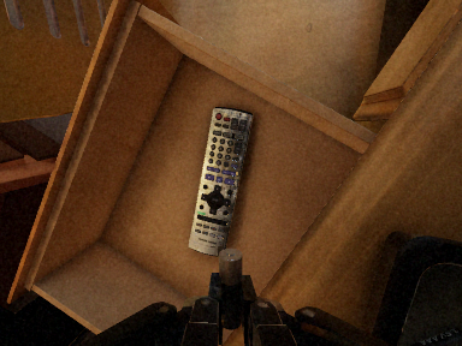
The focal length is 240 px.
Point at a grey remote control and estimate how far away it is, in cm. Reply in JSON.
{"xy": [217, 214], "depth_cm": 31.8}
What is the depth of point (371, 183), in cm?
14.8
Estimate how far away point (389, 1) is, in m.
0.76
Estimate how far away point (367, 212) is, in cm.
14.7
